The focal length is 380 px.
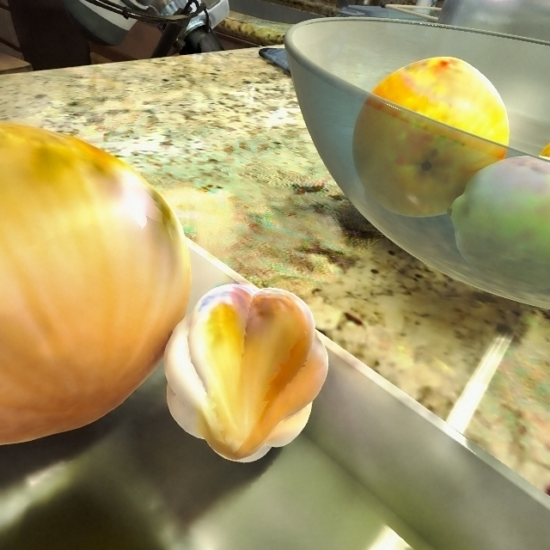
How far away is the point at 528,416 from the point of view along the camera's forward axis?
0.160m

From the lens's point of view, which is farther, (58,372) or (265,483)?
(265,483)

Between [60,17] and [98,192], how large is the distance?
167.1 cm

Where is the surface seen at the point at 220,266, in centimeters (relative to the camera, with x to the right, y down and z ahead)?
(-2.3, -0.3, 16.2)

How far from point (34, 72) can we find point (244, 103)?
9.20 inches

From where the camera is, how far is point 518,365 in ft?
0.592

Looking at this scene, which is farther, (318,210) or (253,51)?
(253,51)

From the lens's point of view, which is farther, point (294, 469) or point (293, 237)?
point (293, 237)

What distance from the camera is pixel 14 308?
0.260 ft

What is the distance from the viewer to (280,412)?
0.322 ft

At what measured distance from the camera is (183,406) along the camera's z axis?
99 mm

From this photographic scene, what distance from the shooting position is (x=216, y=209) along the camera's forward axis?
253mm

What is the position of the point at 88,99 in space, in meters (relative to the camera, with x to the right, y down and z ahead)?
(-0.185, -0.174, 0.378)

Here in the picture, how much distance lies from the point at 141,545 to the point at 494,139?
8.55 inches

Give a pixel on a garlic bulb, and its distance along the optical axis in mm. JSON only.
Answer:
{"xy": [219, 388], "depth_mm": 92}

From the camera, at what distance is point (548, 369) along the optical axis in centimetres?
18.0

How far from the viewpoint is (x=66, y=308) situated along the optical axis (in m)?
0.085
